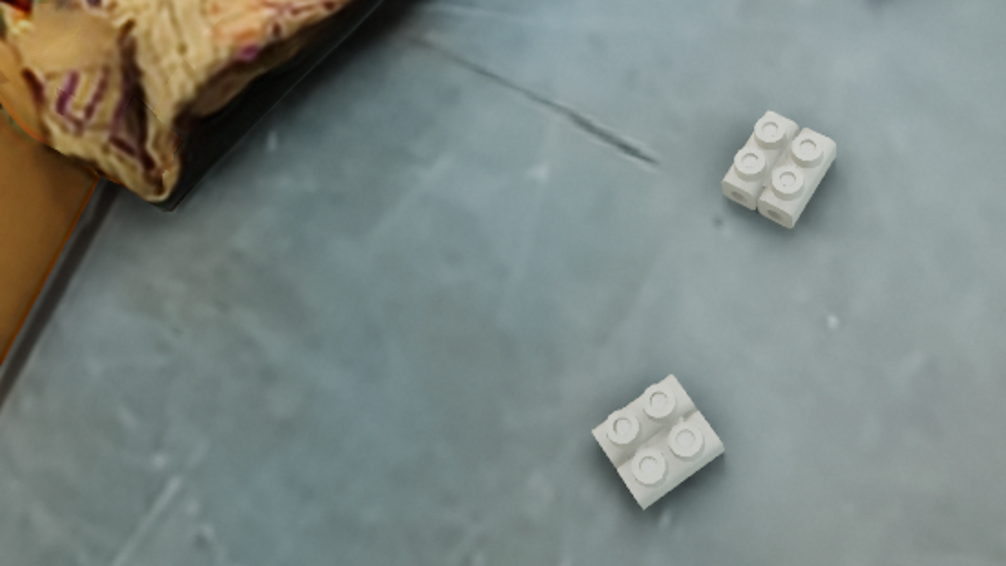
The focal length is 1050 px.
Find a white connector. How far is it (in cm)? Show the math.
Pixel: (676, 431)
Edge pixels: (617, 469), (698, 410)
Span in pixels = sqrt((698 - 617)^2 + (469 - 410)^2) = 100 px
Real span ≈ 2.4 cm
Depth = focal length * real span / span in pixels = 1050 * 2.4 / 100 = 25.2 cm
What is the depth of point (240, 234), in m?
0.305
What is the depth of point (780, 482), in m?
0.249
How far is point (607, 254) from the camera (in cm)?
28.2
